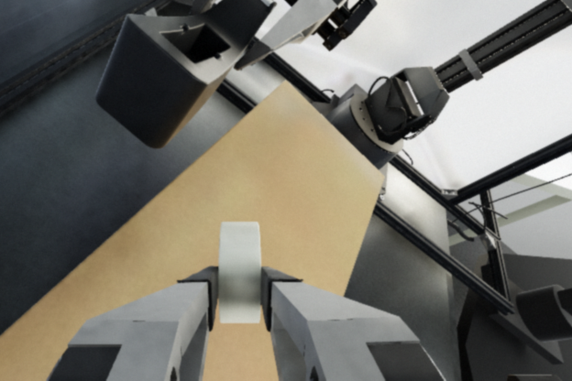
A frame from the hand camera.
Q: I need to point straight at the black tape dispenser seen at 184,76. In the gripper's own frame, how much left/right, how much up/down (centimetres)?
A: left 2.9 cm, then up 8.9 cm
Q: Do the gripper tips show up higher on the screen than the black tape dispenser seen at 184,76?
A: no
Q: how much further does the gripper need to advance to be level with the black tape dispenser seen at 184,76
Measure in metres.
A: roughly 0.049 m
